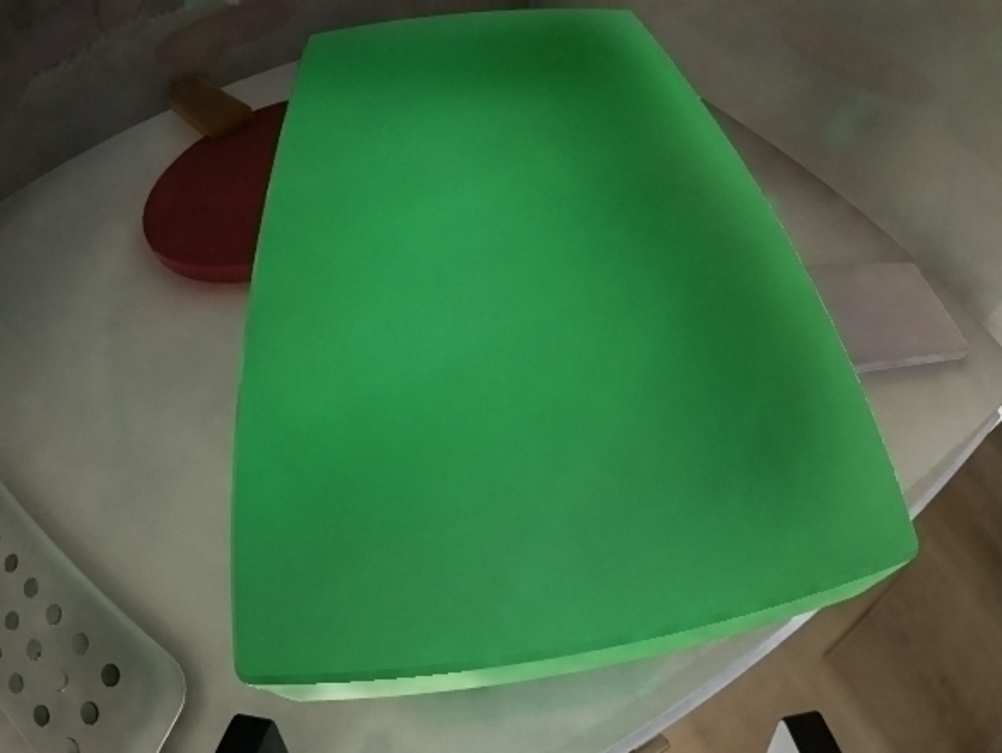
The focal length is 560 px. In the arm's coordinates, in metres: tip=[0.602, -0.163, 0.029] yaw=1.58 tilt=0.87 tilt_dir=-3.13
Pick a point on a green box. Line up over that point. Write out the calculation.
Green box: pixel (469, 223)
Where the gripper would land: (525, 722)
Gap right in the image ≈ -0.008 m
Gap up in the image ≈ 0.061 m
Image right, in the arm's axes = (cos(yaw), sin(yaw)) = (cos(1.58), sin(1.58)) = (-0.009, 1.000)
Image up, in the arm's axes = (-sin(yaw), cos(yaw)) = (-1.000, -0.009)
Move = gap right * image right + gap up * image up = -0.008 * (-0.009, 1.000) + 0.061 * (-1.000, -0.009) = (-0.061, -0.009) m
Target = tip + move = (0.602, -0.163) + (-0.061, -0.009) = (0.541, -0.172) m
Length of the move = sqrt((-0.061)^2 + (-0.009)^2) = 0.062 m
Lined up already (within 0.02 m)? 0.062 >= 0.02, so no
